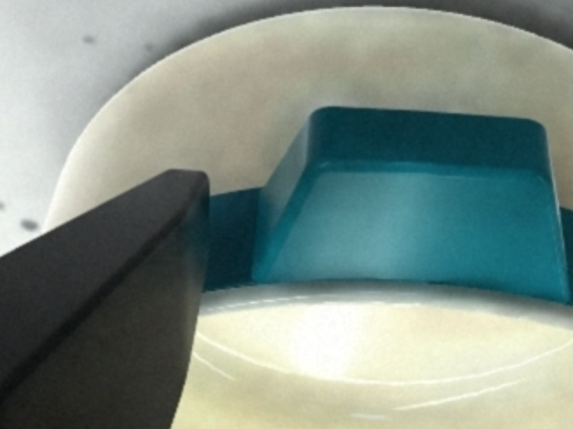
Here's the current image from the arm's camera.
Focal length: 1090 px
Measured from the camera, the surface at x=439, y=210 is 11 cm away.
From the viewpoint of this photo, the surface at x=142, y=168 is 15 cm away.
Straight-line distance, the surface at x=325, y=426 to the surface at x=521, y=323: 5 cm.
Between the surface at x=458, y=27 and the surface at x=521, y=323, the one that comes first in depth is the surface at x=458, y=27.
The 3D distance between the surface at x=142, y=168 and the surface at x=44, y=16 comes to 4 cm.
From the look of it, the surface at x=44, y=16 is 17 cm from the camera.
